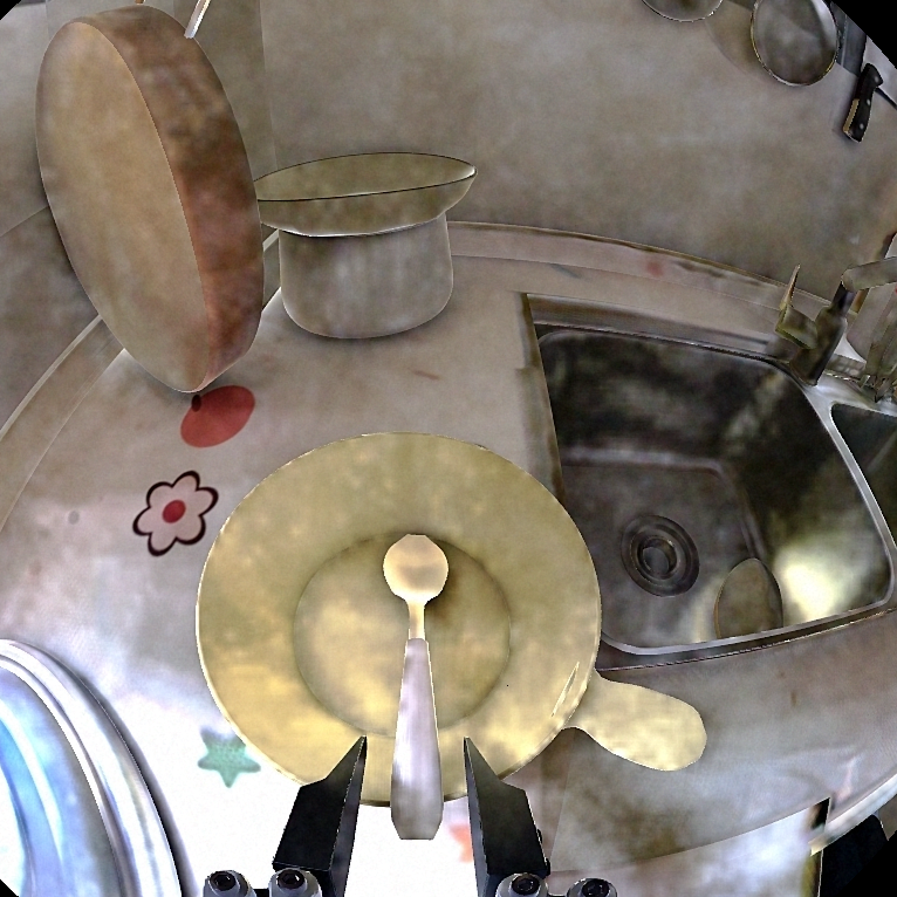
Operator: The grey pot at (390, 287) sits on which side of the fingers, left or right?
Robot: left
Operator: If I'm looking through this camera, how far away is the thick brown disc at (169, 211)? A rough figure will do.
Robot: 6 in
Operator: To get the tool pointing straight at the thick brown disc, which way do I go and by how much? A rough figure will do.
Robot: left: 5 in / up: 8 in
Operator: For the fingers to point straight at the spot at (596, 520), how much horizontal and vertical travel is needed? A rough figure will do.
Robot: right: 8 in / up: 0 in
Operator: How far are you from the spot at (435, 172)? Measure from the fingertips. A rough figure will do.
Robot: 17 in
Operator: Is the spot at (440, 630) on the gripper's line, within 1 in?
Robot: yes
Operator: Quick one: depth of the grey pot? A rough figure will do.
Robot: 12 in
